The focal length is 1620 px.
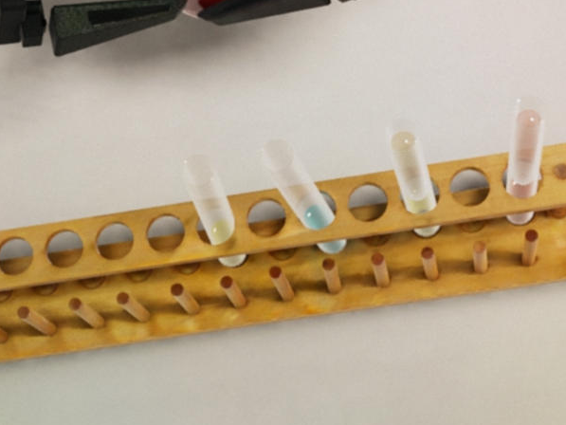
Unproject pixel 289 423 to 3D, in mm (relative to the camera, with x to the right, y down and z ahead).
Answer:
(4, 127, 974)

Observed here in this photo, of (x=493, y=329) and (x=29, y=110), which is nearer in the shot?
(x=493, y=329)

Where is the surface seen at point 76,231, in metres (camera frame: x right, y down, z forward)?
(-0.118, 0.011, 0.926)

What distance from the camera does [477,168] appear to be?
90.8 cm

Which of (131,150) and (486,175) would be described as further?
(131,150)

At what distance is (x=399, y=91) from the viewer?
1012 millimetres

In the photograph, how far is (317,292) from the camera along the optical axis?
97.6 centimetres

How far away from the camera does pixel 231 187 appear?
1.010 metres

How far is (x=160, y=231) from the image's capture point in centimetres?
100.9

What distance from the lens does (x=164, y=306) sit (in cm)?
98.4

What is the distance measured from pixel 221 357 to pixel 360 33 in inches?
8.73

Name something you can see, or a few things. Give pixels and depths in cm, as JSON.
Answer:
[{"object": "wooden test tube rack", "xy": [141, 286], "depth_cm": 98.9}]

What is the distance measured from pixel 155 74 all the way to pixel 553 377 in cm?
31.3

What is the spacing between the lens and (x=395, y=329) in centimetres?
97.9

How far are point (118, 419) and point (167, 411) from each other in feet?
0.101

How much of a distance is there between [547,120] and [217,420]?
0.274m

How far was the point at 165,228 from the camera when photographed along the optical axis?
39.73 inches

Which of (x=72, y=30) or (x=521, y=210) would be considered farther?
(x=521, y=210)
